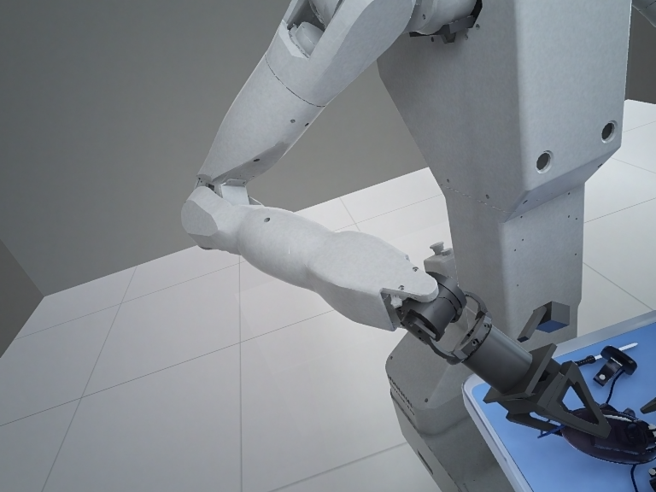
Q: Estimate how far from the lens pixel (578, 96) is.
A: 0.573 m
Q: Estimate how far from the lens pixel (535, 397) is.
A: 0.442 m
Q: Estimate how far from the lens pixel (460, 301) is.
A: 0.492 m
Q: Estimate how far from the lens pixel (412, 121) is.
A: 0.812 m
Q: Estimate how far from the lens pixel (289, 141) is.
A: 0.657 m
